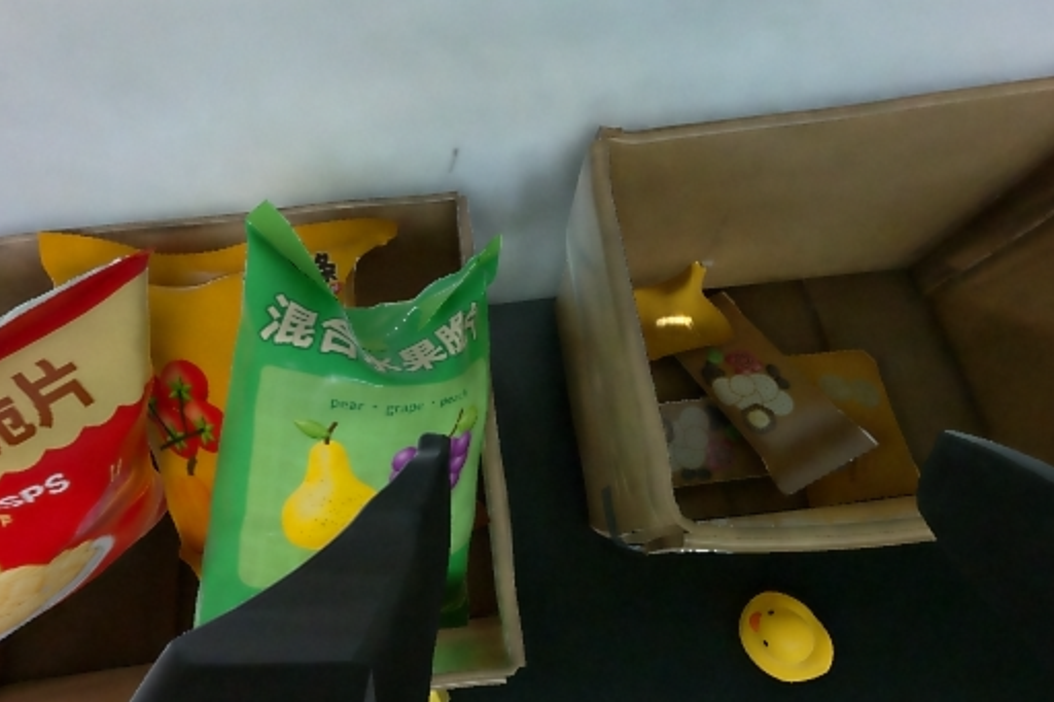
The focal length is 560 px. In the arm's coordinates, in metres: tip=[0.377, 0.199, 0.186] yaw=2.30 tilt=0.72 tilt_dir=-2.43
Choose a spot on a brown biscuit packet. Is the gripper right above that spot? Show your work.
Brown biscuit packet: at (775, 398)
Going straight down, the gripper lands at: (551, 513)
Offset right in the picture ≈ 0.134 m
Offset up in the picture ≈ 0.065 m
Picture right, in the arm's axes = (cos(yaw), sin(yaw)) = (cos(2.30), sin(2.30)) = (-0.666, 0.746)
Picture up, in the arm's axes = (-sin(yaw), cos(yaw)) = (-0.746, -0.666)
Move = offset right · picture right + offset up · picture up = 0.134 · (-0.666, 0.746) + 0.065 · (-0.746, -0.666) = (-0.138, 0.057) m
Target = tip + move = (0.377, 0.199) + (-0.138, 0.057) = (0.239, 0.256) m
Distance to move = √((-0.138)² + 0.057²) = 0.149 m
Lined up (within 0.02 m)? 0.149 ≥ 0.02, so no
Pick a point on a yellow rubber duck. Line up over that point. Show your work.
Yellow rubber duck: at (764, 628)
Going straight down, the gripper lands at: (551, 513)
Offset right in the picture ≈ 0.112 m
Offset up in the picture ≈ -0.064 m
Picture right, in the arm's axes = (cos(yaw), sin(yaw)) = (cos(2.30), sin(2.30)) = (-0.666, 0.746)
Picture up, in the arm's axes = (-sin(yaw), cos(yaw)) = (-0.746, -0.666)
Move = offset right · picture right + offset up · picture up = 0.112 · (-0.666, 0.746) + (-0.064) · (-0.746, -0.666) = (-0.027, 0.126) m
Target = tip + move = (0.377, 0.199) + (-0.027, 0.126) = (0.350, 0.325) m
Distance to move = √((-0.027)² + 0.126²) = 0.129 m
Lined up before moving (within 0.02 m)? 0.129 ≥ 0.02, so no
